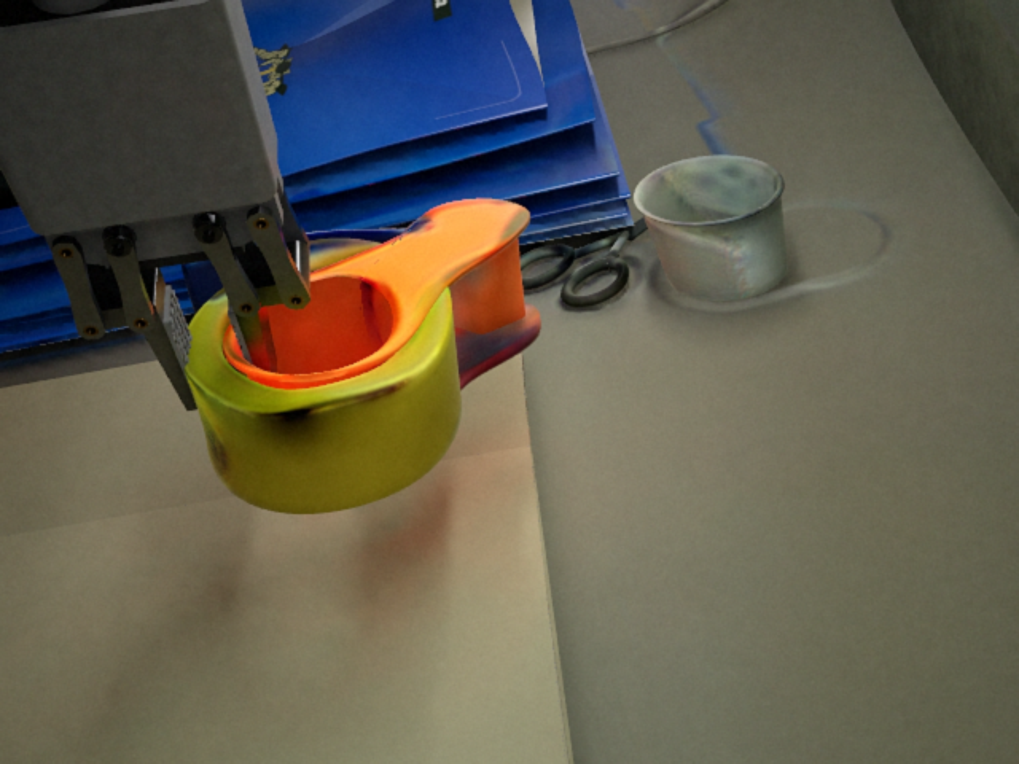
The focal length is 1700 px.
Input: Please work out how wide the small cup is.
Output: Around 7.2cm.
